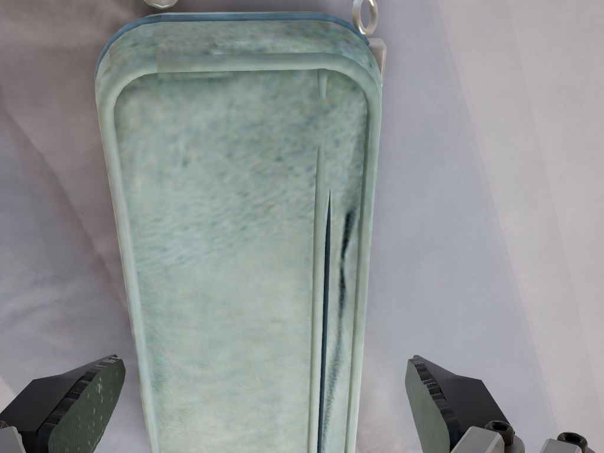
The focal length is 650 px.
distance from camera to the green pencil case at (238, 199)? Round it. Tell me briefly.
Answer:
About 16cm from the camera.
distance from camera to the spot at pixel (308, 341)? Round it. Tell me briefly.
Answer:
About 18cm from the camera.
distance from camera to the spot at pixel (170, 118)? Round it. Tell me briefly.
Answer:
About 14cm from the camera.
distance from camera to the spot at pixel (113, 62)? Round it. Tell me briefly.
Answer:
About 14cm from the camera.
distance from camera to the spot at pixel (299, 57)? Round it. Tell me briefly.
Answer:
About 14cm from the camera.
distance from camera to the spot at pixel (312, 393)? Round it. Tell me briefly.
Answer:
About 19cm from the camera.
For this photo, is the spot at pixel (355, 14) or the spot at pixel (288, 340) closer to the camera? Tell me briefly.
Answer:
I'd say the spot at pixel (355, 14).
